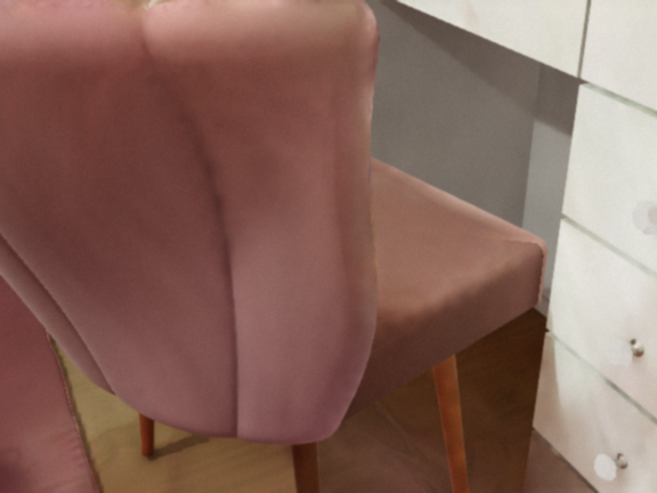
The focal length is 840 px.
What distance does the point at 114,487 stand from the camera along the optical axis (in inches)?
46.26

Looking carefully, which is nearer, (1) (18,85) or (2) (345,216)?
(1) (18,85)

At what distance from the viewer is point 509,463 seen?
3.953 ft

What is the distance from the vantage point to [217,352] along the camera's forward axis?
2.194 ft

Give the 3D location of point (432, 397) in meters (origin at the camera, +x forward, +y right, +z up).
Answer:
(1.333, 0.166, -0.241)

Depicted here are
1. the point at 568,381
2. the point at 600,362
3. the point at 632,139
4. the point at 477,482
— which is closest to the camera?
the point at 632,139

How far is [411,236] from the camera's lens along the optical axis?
90.3cm

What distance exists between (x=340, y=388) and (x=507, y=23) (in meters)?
0.433

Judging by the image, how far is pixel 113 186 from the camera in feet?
1.813

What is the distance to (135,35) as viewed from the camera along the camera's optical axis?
0.478 meters

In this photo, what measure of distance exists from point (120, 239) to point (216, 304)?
91 millimetres

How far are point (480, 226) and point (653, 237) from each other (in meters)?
0.217

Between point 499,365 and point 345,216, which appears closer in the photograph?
point 345,216

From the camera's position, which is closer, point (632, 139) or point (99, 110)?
point (99, 110)

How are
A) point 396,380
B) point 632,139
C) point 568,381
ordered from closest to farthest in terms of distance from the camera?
point 632,139 < point 396,380 < point 568,381

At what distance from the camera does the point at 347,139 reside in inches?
21.10

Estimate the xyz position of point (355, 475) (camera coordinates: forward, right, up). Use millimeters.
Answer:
(1190, 38, -325)

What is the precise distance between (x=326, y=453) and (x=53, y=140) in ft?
2.673

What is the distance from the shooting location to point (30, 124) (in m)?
0.513

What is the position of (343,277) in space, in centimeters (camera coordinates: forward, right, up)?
(60.8, 1.1, -2.3)

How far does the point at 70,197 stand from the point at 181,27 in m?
0.152

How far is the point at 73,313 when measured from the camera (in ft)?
2.266

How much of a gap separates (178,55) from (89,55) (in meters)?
0.050
